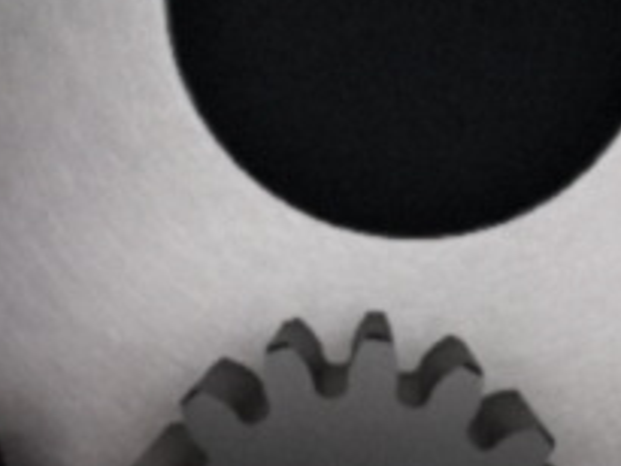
**Question:** What's the spatial distance between pixel (80, 101) and pixel (110, 328) (cm)? No need to be exact. Answer in JSON.
**Answer:** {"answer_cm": 2}

**Question:** For this image, determine the depth of pixel (555, 49). (in cm) No need to be exact. Answer in JSON.
**Answer:** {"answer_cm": 16}

**Question:** So how far away from us is pixel (80, 101) in this picture (cm)? No need to be exact. Answer in JSON.
**Answer:** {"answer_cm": 15}

**Question:** Give the depth of pixel (237, 382) relative to the camera. (in cm) No need to be exact. Answer in JSON.
**Answer:** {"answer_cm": 14}

